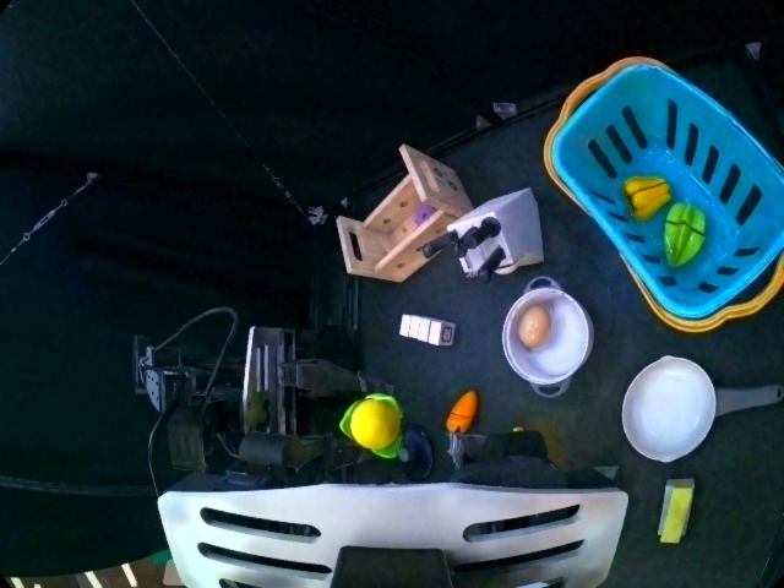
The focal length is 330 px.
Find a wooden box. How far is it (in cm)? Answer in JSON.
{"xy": [381, 262], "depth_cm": 58.4}
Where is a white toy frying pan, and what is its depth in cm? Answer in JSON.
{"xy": [660, 408], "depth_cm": 28.2}
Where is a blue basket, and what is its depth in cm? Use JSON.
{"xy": [651, 108], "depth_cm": 25.7}
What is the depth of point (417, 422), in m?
0.58
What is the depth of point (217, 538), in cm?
7.1
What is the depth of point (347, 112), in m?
0.49
